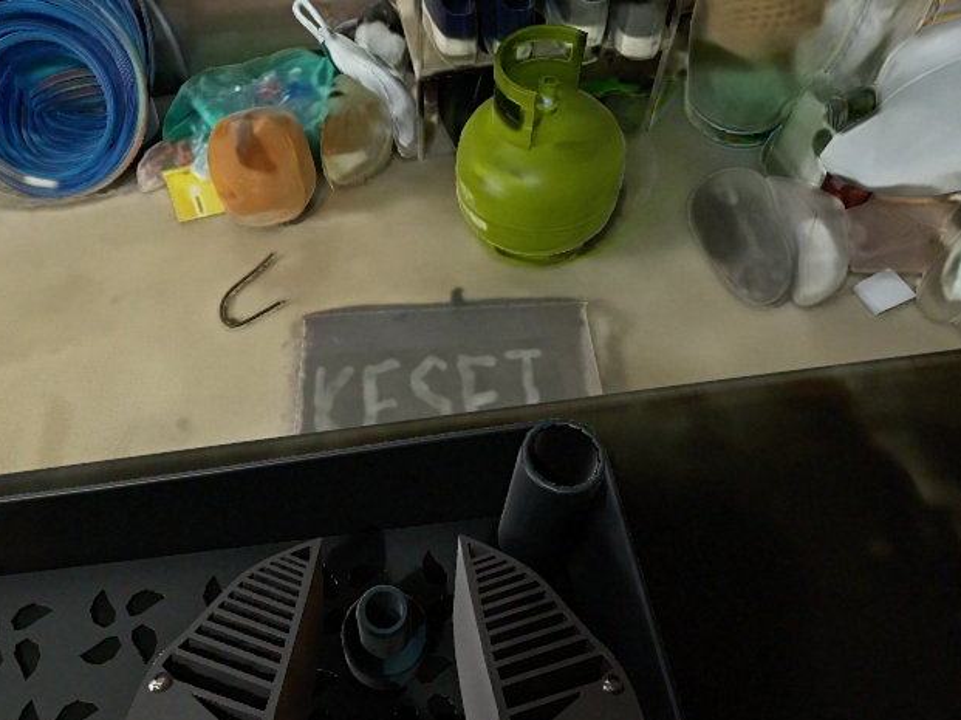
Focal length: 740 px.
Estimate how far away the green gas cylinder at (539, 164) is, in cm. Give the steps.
Real size ~ 35.6 cm
Edges: (507, 261), (584, 31)
Size in pixels = sqrt((584 - 507)**2 + (261 - 31)**2) = 243 px
Depth = focal length * real size / size in pixels = 740 * 35.6 / 243 = 108.4 cm
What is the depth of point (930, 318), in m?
1.130
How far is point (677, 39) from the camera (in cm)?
156.7
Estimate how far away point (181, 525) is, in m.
0.179
